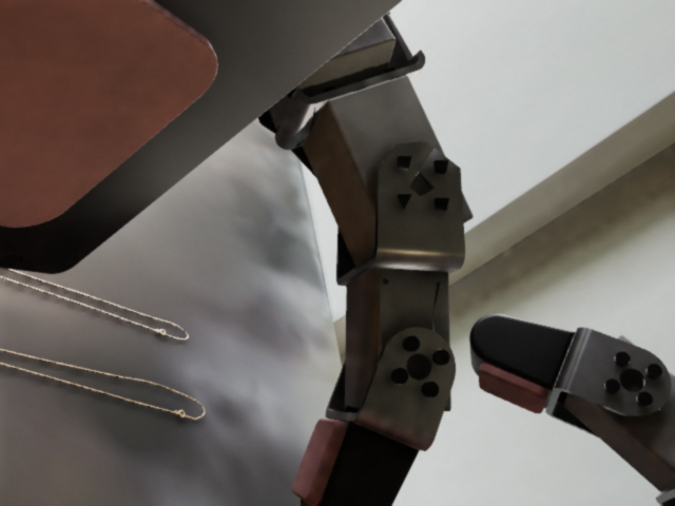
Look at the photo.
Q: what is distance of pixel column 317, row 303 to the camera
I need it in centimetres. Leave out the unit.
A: 61.6
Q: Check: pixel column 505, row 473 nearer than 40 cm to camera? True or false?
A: False
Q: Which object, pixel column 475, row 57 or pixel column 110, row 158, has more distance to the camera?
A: pixel column 475, row 57
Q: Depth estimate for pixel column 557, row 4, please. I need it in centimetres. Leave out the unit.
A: 59.9
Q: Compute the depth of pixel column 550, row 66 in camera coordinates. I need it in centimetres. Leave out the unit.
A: 57.0
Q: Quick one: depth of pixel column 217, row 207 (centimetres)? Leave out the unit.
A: 58.0
